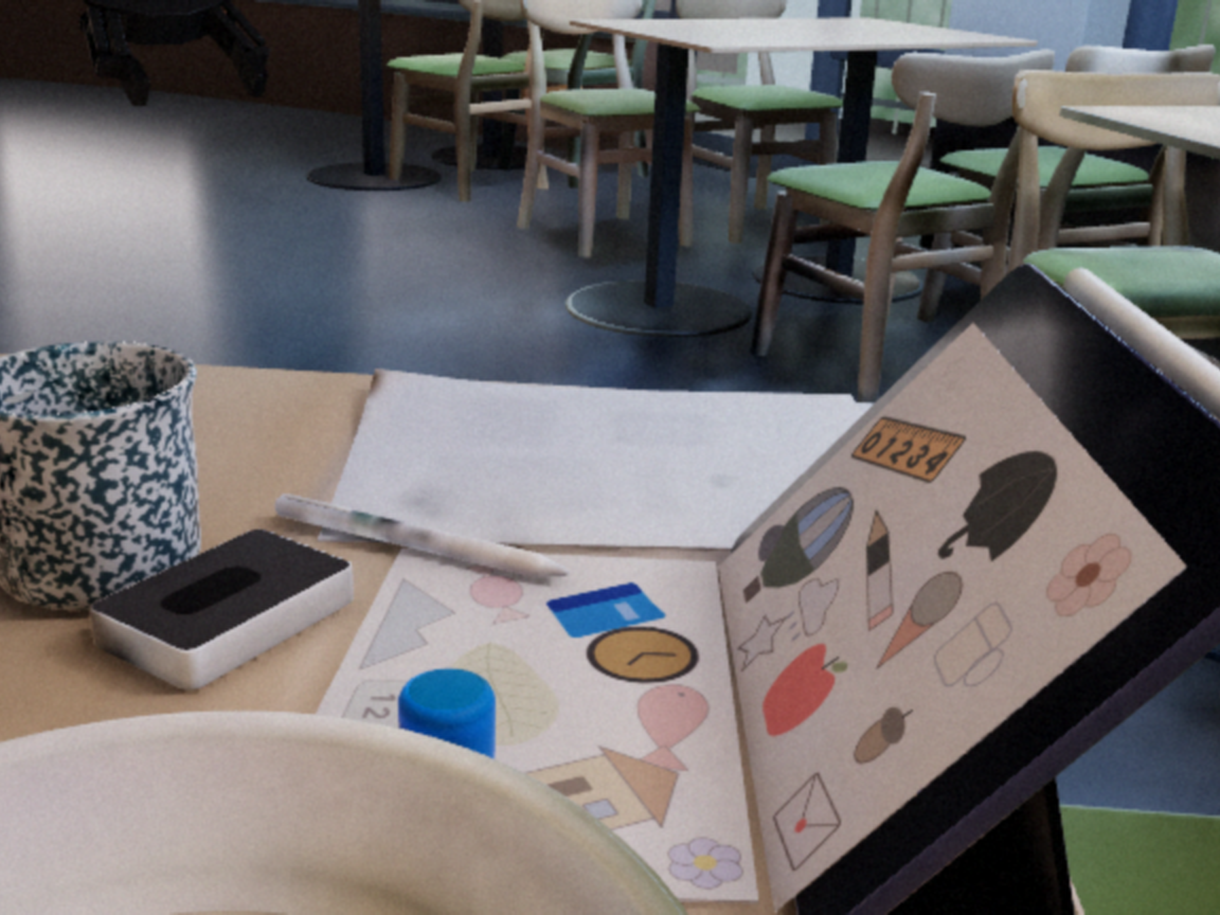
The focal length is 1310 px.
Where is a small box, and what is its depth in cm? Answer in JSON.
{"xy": [248, 579], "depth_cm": 52.5}
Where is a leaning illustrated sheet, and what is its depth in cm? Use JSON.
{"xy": [958, 473], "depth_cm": 46.8}
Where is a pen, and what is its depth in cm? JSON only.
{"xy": [507, 555], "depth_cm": 56.5}
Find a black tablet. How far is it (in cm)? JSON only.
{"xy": [1187, 460], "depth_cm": 37.1}
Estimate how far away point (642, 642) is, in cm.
52.1
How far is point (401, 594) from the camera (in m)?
0.55
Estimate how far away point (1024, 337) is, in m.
0.50
